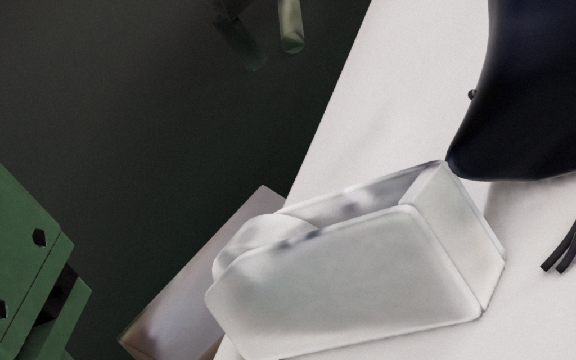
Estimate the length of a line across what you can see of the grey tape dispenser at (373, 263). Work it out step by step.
Physical size ≈ 24.9 cm
Endpoints: (211, 314), (491, 228)
Size in pixels = sqrt((491 - 211)^2 + (314 - 228)^2) = 293 px
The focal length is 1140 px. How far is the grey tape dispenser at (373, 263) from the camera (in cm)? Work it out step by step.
Depth = focal length * physical size / size in pixels = 1140 * 24.9 / 293 = 96.9 cm
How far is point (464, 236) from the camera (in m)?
0.860
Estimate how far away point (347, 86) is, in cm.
128.2
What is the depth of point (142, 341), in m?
1.991
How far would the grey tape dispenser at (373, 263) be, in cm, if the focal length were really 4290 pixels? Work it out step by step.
Depth = focal length * physical size / size in pixels = 4290 * 24.9 / 293 = 364.6 cm
